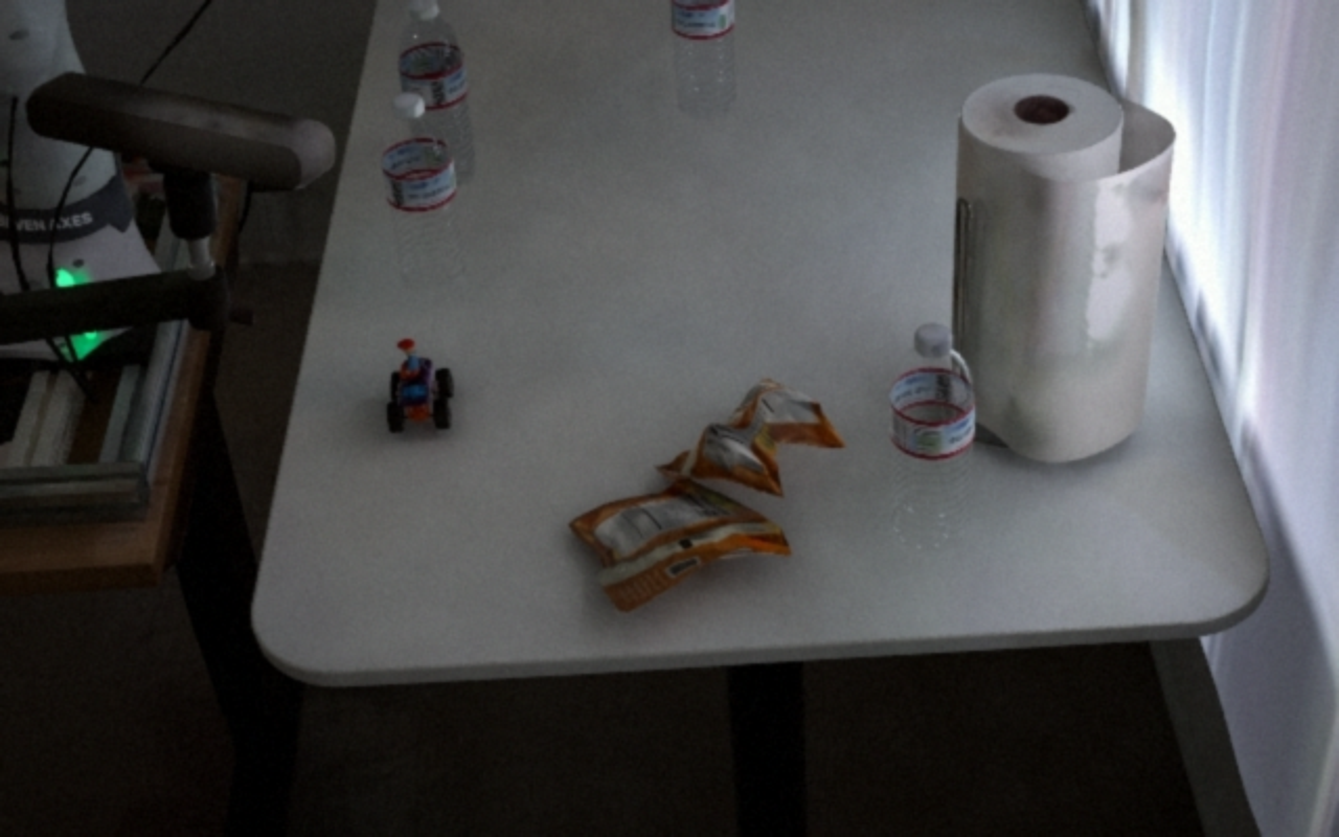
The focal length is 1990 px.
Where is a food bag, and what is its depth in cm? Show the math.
Position in the image: (681, 532)
Opposite edges: (602, 563), (752, 509)
Size in the image = √((752 − 602)² + (563 − 509)²) = 159 px
True size ≈ 13.0 cm
Depth = focal length × true size / size in the image = 1990 × 13.0 / 159 = 162.7 cm
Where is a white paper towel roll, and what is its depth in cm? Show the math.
Position in the image: (1045, 258)
Opposite edges: (1030, 458), (1073, 77)
Size in the image = √((1073 − 1030)² + (458 − 77)²) = 383 px
True size ≈ 30.5 cm
Depth = focal length × true size / size in the image = 1990 × 30.5 / 383 = 158.5 cm
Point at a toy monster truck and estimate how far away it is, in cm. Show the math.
Position in the image: (415, 390)
Opposite edges: (391, 395), (454, 395)
Size in the image = 454 − 391 = 63 px
True size ≈ 5.6 cm
Depth = focal length × true size / size in the image = 1990 × 5.6 / 63 = 176.9 cm
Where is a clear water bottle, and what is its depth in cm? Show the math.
Position in the image: (701, 24)
Opposite edges: (676, 61), (734, 59)
Size in the image = √((734 − 676)² + (61 − 59)²) = 58 px
True size ≈ 5.9 cm
Depth = focal length × true size / size in the image = 1990 × 5.9 / 58 = 202.4 cm
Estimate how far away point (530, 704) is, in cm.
246.8
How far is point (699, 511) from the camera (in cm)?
157.9
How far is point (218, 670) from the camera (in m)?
2.15
